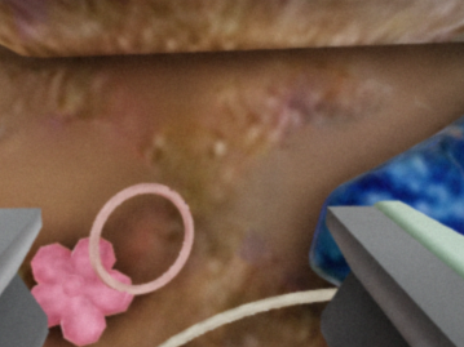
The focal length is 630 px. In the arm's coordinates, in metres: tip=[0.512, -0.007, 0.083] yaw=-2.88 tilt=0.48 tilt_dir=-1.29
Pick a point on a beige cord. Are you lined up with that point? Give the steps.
Beige cord: pixel (220, 321)
Where the gripper would land: (186, 300)
Gap right in the image ≈ 0.008 m
Gap up in the image ≈ -0.006 m
Image right, in the arm's axes = (cos(yaw), sin(yaw)) = (cos(-2.88), sin(-2.88)) = (-0.966, -0.259)
Image up, in the arm's axes = (-sin(yaw), cos(yaw)) = (0.259, -0.966)
Move = gap right × image right + gap up × image up = 0.008 × (-0.966, -0.259) + (-0.006) × (0.259, -0.966) = (-0.009, 0.004) m
Goal = tip + move = (0.512, -0.007) + (-0.009, 0.004) = (0.503, -0.003) m
Length of the move = √((-0.009)² + 0.004²) = 0.010 m
Lined up (within 0.02 m)? 0.010 < 0.02, so yes
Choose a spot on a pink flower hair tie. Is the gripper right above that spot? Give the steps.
Pink flower hair tie: pixel (82, 274)
Where the gripper would land: (186, 300)
Gap right in the image ≈ -0.026 m
Gap up in the image ≈ 0.006 m
Image right, in the arm's axes = (cos(yaw), sin(yaw)) = (cos(-2.88), sin(-2.88)) = (-0.966, -0.259)
Image up, in the arm's axes = (-sin(yaw), cos(yaw)) = (0.259, -0.966)
Move = gap right × image right + gap up × image up = -0.026 × (-0.966, -0.259) + 0.006 × (0.259, -0.966) = (0.027, 0.001) m
Goal = tip + move = (0.512, -0.007) + (0.027, 0.001) = (0.539, -0.006) m
Length of the move = √(0.027² + 0.001²) = 0.027 m
Lined up (within 0.02 m)? 0.027 ≥ 0.02, so no
